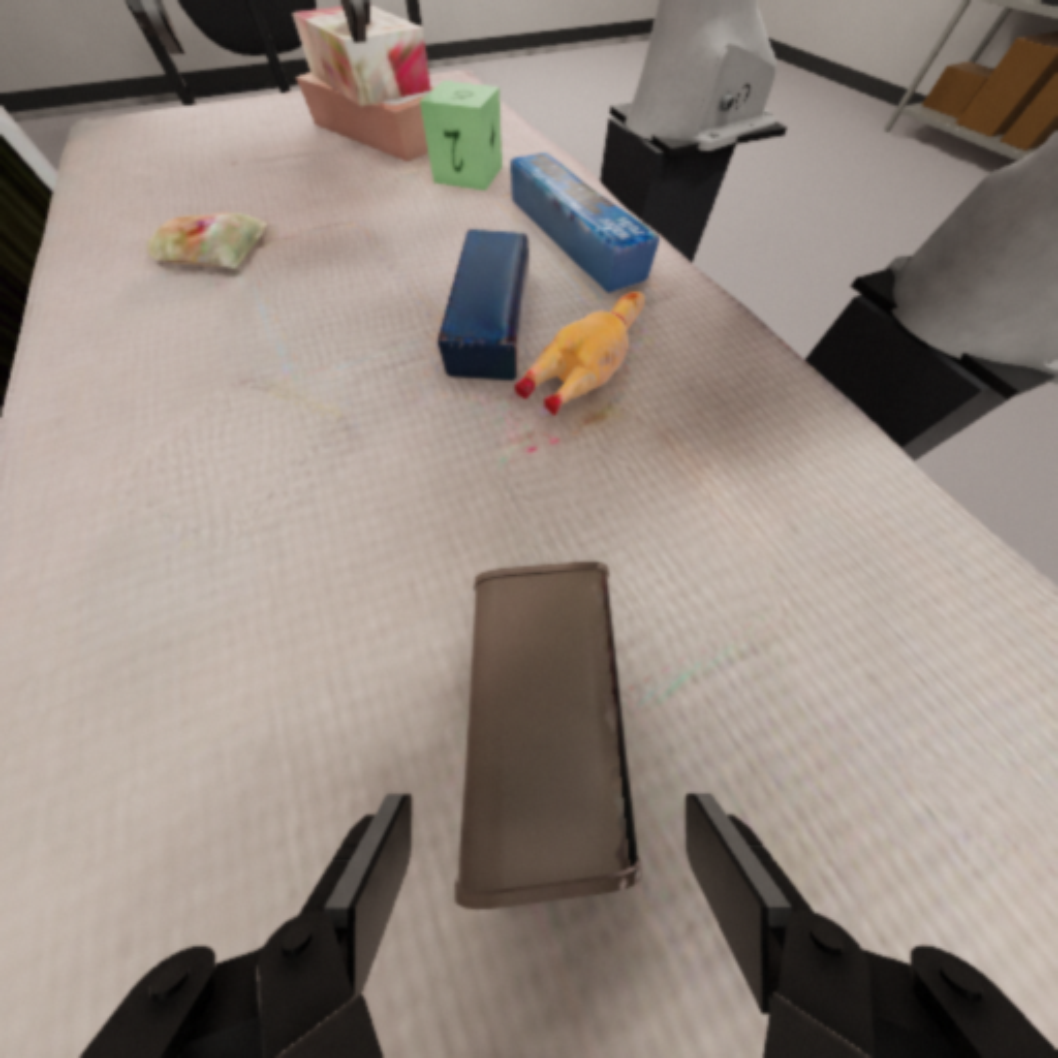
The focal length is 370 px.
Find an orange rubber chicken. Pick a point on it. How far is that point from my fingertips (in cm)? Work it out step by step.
Where the fingertips would meet: at (547, 807), depth ≈ 12.0 cm
Orange rubber chicken: at (594, 352), depth ≈ 26.1 cm
Forward = object depth - fingertip depth = 26.1 - 12.0 = 14.1 cm
Right of the fingertips ≈ 4.0 cm
Down from the fingertips ≈ -21.8 cm
Straight-line distance = √(forward² + right² + down²) = √(14.1² + 4.0² + (-21.8)²) = 26.3 cm
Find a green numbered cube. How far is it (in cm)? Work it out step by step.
Position in the image: (453, 143)
Edge pixels: (426, 137), (499, 133)
Span in the image = √((499 - 426)² + (137 - 133)²) = 73 px
Physical span ≈ 8.7 cm
Depth = focal length · physical span / span in the image = 370 · 8.7 / 73 = 44.1 cm
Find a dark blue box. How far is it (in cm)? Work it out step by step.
Position in the image: (494, 319)
Edge pixels: (448, 301), (524, 309)
Span in the image = √((524 - 448)² + (309 - 301)²) = 76 px
Physical span ≈ 6.0 cm
Depth = focal length · physical span / span in the image = 370 · 6.0 / 76 = 29.2 cm
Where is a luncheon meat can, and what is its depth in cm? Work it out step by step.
Position in the image: (550, 726)
Edge pixels: (467, 742), (623, 724)
Span in the image = √((623 - 467)² + (742 - 724)²) = 157 px
Physical span ≈ 4.8 cm
Depth = focal length · physical span / span in the image = 370 · 4.8 / 157 = 11.3 cm
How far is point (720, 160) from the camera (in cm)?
55.2
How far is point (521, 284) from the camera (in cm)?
30.4
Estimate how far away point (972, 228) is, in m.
0.296
